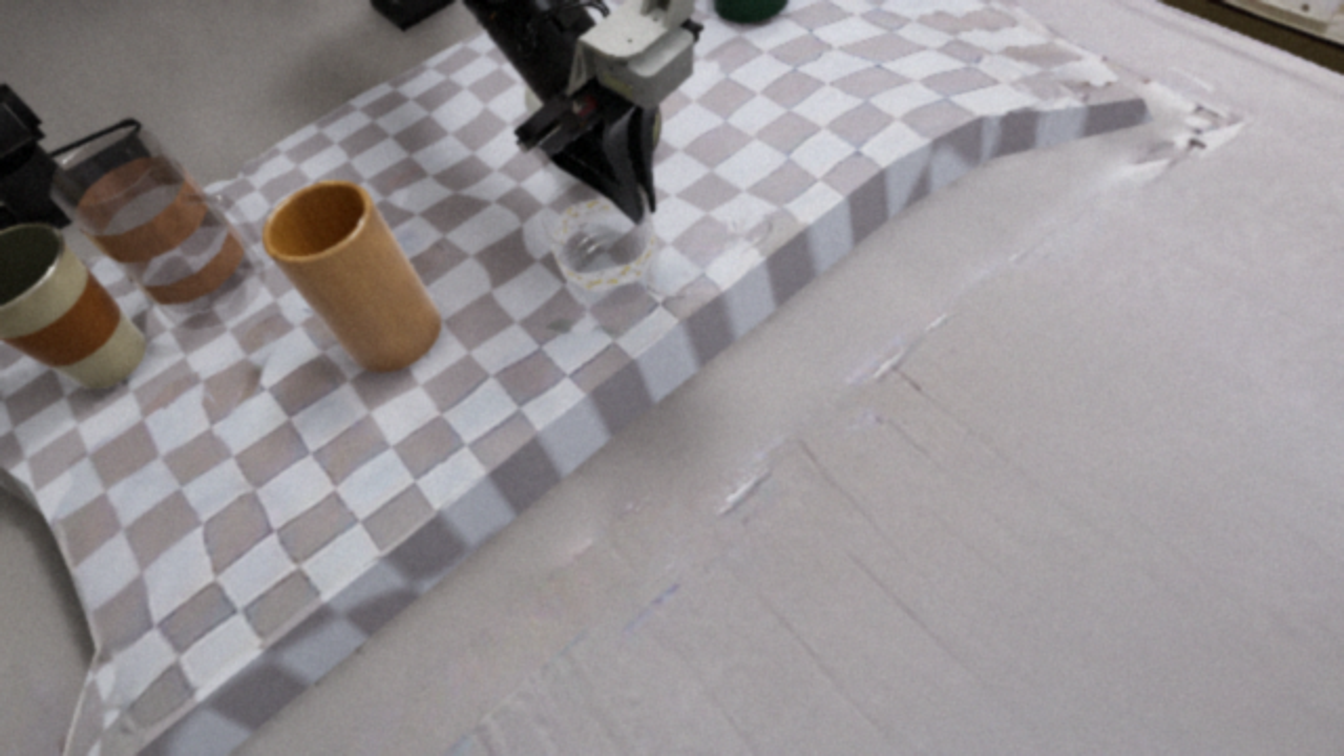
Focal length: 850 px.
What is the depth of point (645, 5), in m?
0.447
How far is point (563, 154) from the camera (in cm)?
57.8
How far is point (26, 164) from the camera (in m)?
0.798
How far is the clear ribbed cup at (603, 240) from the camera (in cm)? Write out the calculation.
True span ≈ 7.2 cm
Edge pixels: (552, 253), (654, 229)
Apparent span = √((654 - 552)² + (253 - 229)²) = 105 px
Distance = focal length · true span / apparent span = 850 · 7.2 / 105 = 58.3 cm
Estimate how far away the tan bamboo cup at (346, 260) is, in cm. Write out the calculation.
True span ≈ 13.6 cm
Edge pixels: (293, 193), (423, 356)
Apparent span = √((423 - 293)² + (356 - 193)²) = 208 px
Distance = focal length · true span / apparent span = 850 · 13.6 / 208 = 55.6 cm
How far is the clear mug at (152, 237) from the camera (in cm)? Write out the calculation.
True span ≈ 8.1 cm
Edge pixels: (120, 270), (201, 189)
Apparent span = √((201 - 120)² + (270 - 189)²) = 115 px
Distance = focal length · true span / apparent span = 850 · 8.1 / 115 = 59.9 cm
